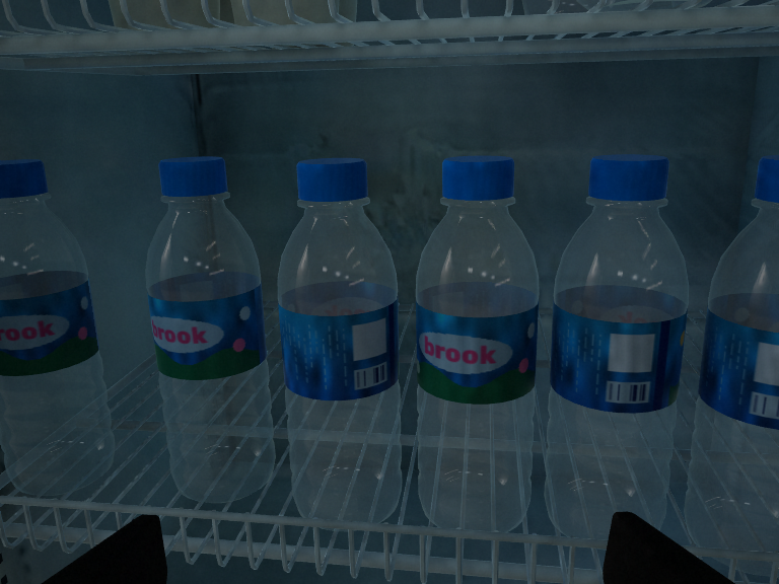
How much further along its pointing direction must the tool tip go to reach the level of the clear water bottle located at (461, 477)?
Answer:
It's 15.4 cm.
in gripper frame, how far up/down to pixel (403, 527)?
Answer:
The TCP, moving up or down in the gripper's frame to center on pixel (403, 527), needs to go 11.3 cm down.
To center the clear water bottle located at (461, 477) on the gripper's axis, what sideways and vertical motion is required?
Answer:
To line the gripper up with the clear water bottle located at (461, 477) in its own frame, it should move 3.3 cm to the right and 11.0 cm down.
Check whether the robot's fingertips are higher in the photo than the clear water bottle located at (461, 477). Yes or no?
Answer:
No.
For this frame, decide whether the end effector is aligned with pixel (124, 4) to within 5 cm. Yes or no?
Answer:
No
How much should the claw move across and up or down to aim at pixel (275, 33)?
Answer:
The move is 4.2 cm to the left and 7.3 cm up.
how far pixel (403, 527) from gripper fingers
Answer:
My estimate: 16.9 cm.
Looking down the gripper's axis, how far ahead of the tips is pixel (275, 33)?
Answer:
Something like 17.9 cm.
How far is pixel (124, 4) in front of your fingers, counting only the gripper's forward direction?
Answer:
Estimated 16.9 cm.
